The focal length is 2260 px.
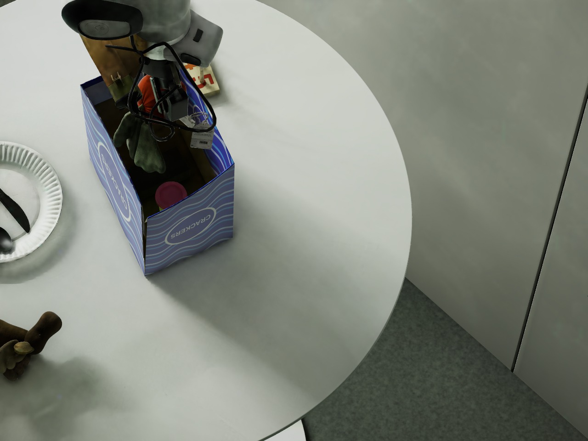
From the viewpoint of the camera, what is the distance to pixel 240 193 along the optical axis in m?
3.705

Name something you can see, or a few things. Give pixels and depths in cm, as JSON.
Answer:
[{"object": "brown plush toy", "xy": [15, 343], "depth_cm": 349.7}, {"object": "black knife", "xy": [21, 220], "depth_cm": 366.7}, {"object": "radish plush toy", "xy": [132, 127], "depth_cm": 342.1}]

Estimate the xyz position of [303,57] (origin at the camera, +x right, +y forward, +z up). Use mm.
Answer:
(16, 3832, 277)

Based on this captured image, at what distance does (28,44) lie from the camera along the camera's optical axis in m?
3.832

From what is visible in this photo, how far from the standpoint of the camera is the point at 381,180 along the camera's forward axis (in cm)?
372.2

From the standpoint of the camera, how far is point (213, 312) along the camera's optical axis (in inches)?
141.76

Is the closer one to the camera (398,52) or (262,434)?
(262,434)

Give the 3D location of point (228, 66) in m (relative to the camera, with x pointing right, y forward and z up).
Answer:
(-0.111, 3.820, 0.260)

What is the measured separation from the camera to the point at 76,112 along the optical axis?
3.771 metres

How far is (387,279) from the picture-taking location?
11.929 ft

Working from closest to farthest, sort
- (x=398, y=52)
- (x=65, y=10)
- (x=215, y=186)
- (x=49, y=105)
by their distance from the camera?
(x=65, y=10)
(x=215, y=186)
(x=49, y=105)
(x=398, y=52)

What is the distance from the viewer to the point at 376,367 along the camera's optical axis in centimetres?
474.1

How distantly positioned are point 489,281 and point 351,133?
0.868 metres

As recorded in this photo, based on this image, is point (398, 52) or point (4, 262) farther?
point (398, 52)

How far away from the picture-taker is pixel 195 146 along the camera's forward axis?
337.6 cm

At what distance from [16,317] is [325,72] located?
67.9cm

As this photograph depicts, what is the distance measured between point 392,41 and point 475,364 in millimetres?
881

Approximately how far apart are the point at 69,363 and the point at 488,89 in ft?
3.132
